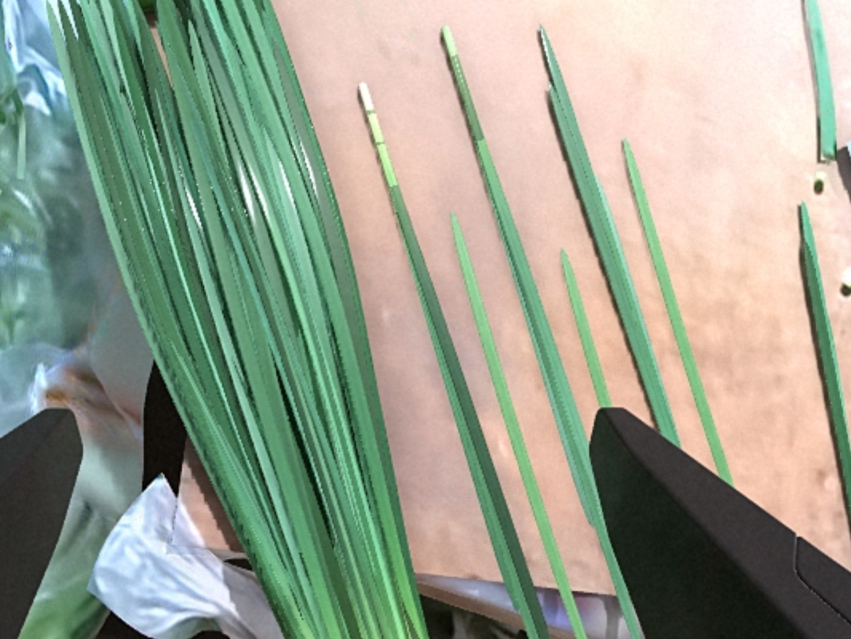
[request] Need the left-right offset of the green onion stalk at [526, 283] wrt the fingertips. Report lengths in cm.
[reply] 7.8cm to the right.
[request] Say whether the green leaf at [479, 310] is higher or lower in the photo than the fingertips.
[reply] Higher.
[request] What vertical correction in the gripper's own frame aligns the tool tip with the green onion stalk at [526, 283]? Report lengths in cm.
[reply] 6.7cm down.
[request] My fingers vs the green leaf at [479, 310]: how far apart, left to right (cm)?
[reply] 5.7cm to the right.
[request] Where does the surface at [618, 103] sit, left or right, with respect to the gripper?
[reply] Right.
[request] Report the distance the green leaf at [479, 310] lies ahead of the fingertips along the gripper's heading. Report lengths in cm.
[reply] 17.1cm.
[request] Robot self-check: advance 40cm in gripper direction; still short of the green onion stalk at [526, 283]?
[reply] No.
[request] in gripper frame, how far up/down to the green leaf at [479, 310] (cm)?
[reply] 7.7cm down.
